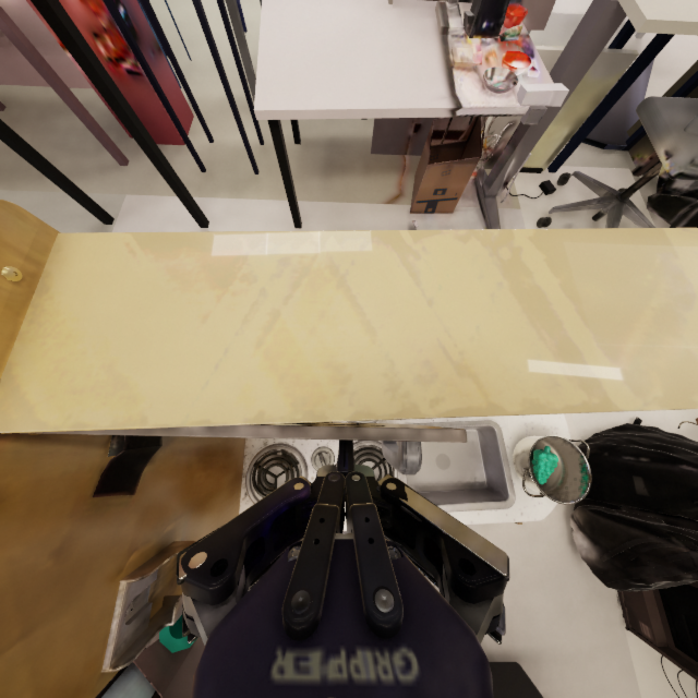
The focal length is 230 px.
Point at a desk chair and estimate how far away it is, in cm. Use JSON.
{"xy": [675, 147], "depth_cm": 99.6}
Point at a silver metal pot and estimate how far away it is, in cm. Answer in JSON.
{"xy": [577, 480], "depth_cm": 49.4}
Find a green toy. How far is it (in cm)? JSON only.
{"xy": [548, 460], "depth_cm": 50.6}
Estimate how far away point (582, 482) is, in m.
0.48
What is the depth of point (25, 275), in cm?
16.7
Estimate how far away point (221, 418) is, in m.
0.15
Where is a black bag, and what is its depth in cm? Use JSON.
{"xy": [645, 561], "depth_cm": 73.5}
